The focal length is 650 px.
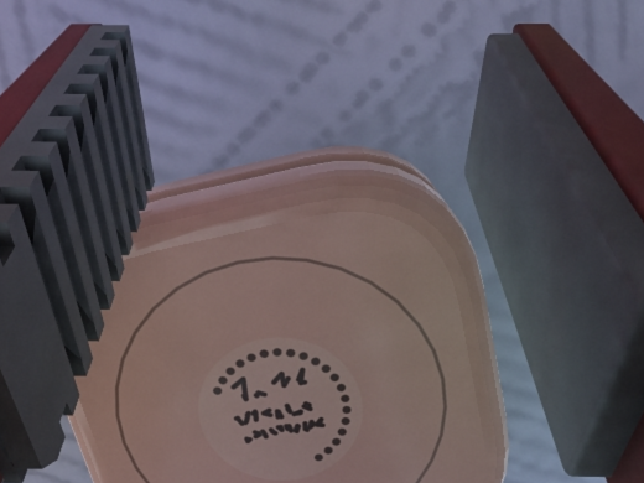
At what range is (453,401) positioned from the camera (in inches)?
4.13

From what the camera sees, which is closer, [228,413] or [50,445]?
[50,445]

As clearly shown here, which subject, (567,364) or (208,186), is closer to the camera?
(567,364)

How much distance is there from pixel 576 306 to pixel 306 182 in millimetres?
54

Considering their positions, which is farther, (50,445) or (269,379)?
(269,379)

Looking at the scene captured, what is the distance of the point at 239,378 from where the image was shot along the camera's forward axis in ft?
0.336

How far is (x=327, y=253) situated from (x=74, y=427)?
0.167 ft

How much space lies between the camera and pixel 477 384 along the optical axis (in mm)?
104

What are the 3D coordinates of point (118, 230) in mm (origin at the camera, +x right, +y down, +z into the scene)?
(-21, -1, 66)

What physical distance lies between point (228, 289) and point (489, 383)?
0.044 meters

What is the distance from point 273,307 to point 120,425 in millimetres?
32

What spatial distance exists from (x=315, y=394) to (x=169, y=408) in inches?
0.92

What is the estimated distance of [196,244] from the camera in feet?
0.311

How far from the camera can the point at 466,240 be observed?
9.9 cm

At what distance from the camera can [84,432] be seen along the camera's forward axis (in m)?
0.106

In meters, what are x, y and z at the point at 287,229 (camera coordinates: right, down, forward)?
(-0.005, -0.002, 0.095)

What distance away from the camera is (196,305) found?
0.098 meters

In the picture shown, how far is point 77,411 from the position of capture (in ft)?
0.342

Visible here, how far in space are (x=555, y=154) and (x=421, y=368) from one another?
2.31 inches

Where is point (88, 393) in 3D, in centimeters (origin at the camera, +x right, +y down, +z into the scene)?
(-3.7, 2.4, 10.3)

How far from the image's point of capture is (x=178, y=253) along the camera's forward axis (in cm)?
9.5
